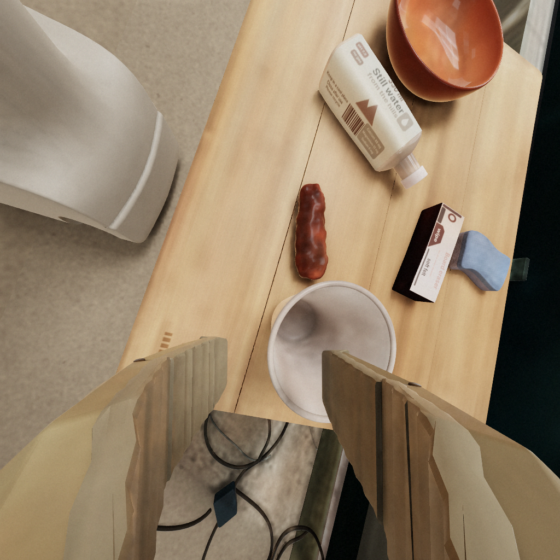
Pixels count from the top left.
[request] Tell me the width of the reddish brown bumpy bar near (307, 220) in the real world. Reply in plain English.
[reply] I'd estimate 0.042 m.
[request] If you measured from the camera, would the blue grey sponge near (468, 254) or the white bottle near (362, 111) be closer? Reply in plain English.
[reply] The white bottle, I think.
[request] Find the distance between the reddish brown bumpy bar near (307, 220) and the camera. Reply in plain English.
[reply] That's 0.222 m.
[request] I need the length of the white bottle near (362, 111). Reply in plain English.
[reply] About 0.192 m, I think.
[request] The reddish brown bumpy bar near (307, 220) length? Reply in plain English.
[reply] It comes to about 0.131 m.
